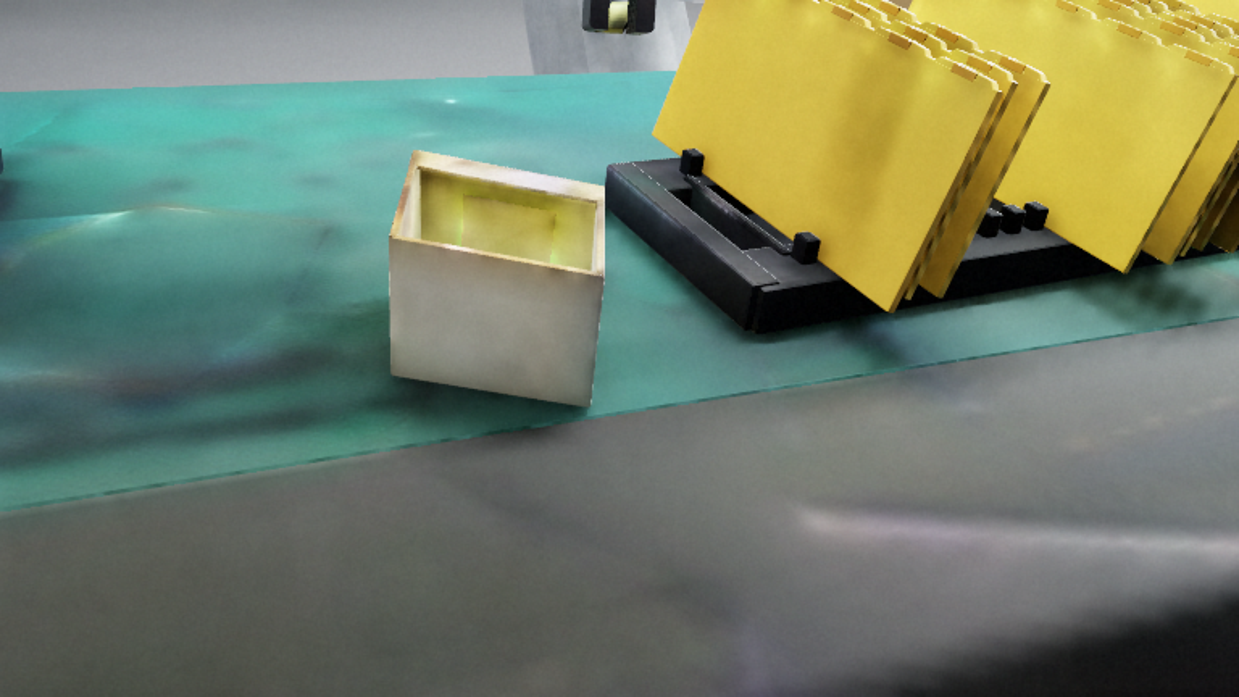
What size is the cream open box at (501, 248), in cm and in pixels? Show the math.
Real span ≈ 9.8 cm
Endpoints: (478, 390), (514, 169)
Span in the image = √((514 - 478)² + (390 - 169)²) = 224 px
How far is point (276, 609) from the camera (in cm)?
38.7
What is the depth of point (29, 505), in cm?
41.5
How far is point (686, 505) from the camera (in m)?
0.456
